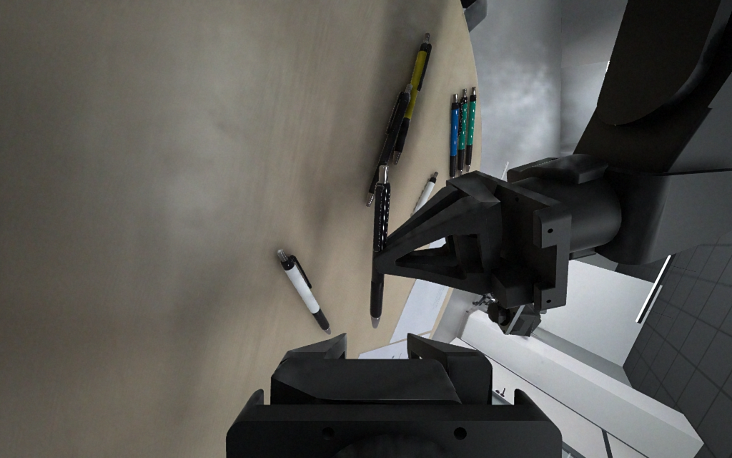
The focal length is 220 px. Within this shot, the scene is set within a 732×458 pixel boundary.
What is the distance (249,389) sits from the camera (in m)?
0.22

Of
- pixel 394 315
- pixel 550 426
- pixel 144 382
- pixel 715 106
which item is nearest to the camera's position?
pixel 550 426

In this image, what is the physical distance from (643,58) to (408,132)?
18.8 cm

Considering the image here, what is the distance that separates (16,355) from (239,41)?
0.682 feet

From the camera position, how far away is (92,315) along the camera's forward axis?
0.410ft

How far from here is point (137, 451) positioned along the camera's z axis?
0.534 feet

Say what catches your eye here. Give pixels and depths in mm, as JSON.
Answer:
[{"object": "black writing instrument", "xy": [382, 220], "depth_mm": 150}, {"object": "white writing instrument", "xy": [319, 315], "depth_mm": 244}, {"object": "yellow writing instrument", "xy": [402, 137], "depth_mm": 256}, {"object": "green writing utensil", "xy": [468, 160], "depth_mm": 414}, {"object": "green writing instrument", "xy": [462, 132], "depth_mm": 363}]

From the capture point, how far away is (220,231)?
15.9 cm

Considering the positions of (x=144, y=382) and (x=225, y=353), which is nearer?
(x=144, y=382)

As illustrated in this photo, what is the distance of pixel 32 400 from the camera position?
0.12 metres

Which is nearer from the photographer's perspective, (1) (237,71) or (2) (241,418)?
(2) (241,418)

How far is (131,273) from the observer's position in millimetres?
131

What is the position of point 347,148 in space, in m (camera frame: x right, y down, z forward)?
(-0.018, -0.081, 0.217)

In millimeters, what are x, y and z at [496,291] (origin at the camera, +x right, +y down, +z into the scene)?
(86, 41, 142)

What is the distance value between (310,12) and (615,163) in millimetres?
229

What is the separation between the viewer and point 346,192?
0.23m

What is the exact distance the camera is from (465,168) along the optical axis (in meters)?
0.44

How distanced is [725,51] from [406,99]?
0.643 feet
